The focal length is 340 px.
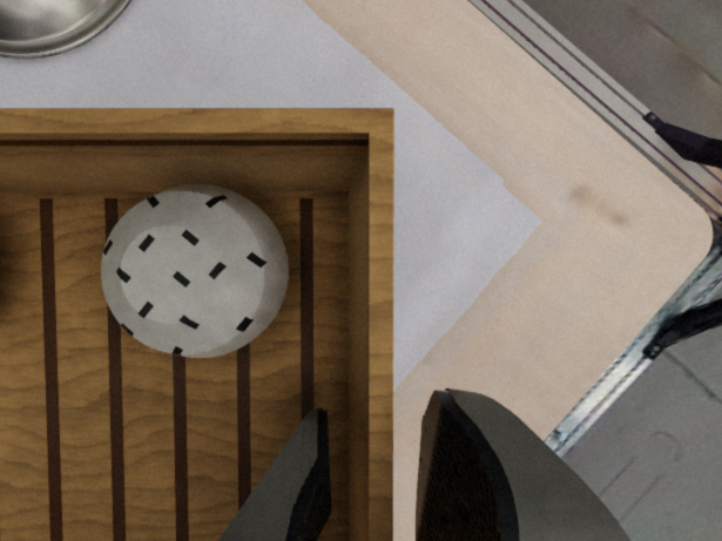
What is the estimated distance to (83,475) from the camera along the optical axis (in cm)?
10.6

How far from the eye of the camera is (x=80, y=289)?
0.104m

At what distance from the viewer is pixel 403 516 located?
0.224m

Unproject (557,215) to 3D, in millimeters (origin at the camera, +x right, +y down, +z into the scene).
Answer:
(125, -35, 217)

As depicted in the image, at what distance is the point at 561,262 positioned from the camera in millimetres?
219

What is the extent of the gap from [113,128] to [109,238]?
1.15 inches

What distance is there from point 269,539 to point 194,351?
45 mm

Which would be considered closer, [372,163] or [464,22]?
[372,163]

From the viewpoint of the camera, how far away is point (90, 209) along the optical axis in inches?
4.04

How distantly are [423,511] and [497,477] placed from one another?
0.041m

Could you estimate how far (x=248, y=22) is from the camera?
7.42 inches

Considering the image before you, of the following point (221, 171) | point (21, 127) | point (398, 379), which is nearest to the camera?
point (21, 127)

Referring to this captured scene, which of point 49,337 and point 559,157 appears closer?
point 49,337

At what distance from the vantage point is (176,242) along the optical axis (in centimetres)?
7.8

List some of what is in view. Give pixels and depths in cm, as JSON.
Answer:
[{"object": "white speckled ball", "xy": [200, 288], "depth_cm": 7.8}]

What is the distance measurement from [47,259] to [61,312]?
17 millimetres

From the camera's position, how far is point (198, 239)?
0.255ft

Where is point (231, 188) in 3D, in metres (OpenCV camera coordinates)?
(-0.039, -0.025, 0.101)
